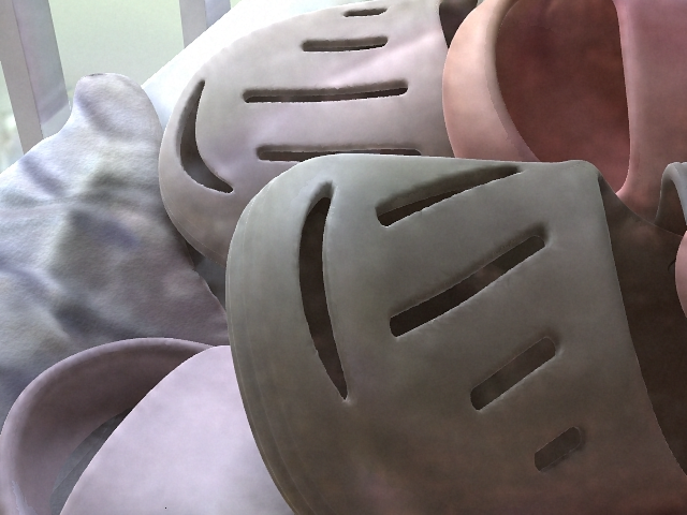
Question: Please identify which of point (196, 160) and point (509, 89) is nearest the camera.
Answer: It looks like point (509, 89) is nearer.

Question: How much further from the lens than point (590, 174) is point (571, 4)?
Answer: About 115 millimetres further away.

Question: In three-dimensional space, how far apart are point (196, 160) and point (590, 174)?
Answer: Close to 212 millimetres.

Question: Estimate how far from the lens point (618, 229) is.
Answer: Estimated at 424 millimetres.

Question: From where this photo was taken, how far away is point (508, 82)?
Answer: The camera is 467 millimetres from point (508, 82).

